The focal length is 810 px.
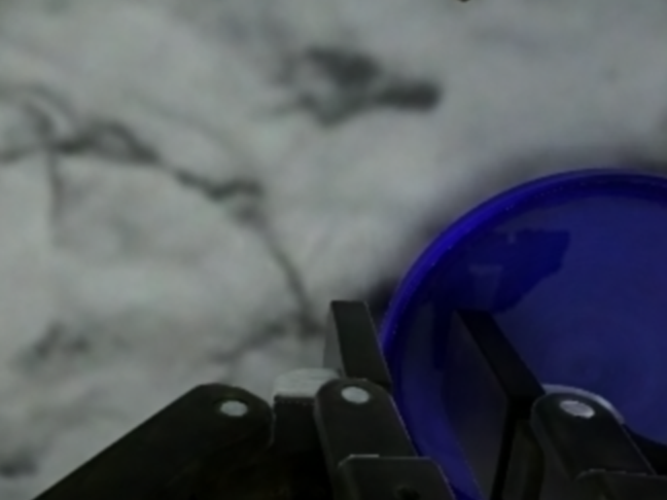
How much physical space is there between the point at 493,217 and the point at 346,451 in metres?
0.078

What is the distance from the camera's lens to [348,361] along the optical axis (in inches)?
5.49

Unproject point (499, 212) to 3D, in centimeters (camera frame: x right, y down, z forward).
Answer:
(3.3, -0.8, 17.1)

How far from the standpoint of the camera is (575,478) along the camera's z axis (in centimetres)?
11.0

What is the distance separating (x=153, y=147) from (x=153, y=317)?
3.8cm

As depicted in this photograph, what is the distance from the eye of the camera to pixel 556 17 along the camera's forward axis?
16.1 cm

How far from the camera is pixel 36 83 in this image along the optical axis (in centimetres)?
15.5

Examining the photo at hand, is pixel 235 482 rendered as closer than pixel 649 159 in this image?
Yes

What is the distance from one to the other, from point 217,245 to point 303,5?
5.2 centimetres

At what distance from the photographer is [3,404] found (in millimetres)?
178

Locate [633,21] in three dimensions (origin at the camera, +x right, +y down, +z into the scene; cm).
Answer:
(5.6, -4.3, 16.3)

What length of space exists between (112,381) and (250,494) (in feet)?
0.247

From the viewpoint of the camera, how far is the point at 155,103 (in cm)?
15.9

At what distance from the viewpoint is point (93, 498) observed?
92 mm

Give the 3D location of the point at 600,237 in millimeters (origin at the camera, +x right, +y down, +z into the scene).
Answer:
(53, -3, 173)

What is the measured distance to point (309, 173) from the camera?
0.548ft

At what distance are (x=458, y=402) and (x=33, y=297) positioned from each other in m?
0.091

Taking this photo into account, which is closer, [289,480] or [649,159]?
[289,480]

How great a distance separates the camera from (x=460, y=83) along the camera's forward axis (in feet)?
0.537

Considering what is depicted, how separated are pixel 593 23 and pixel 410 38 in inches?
1.35
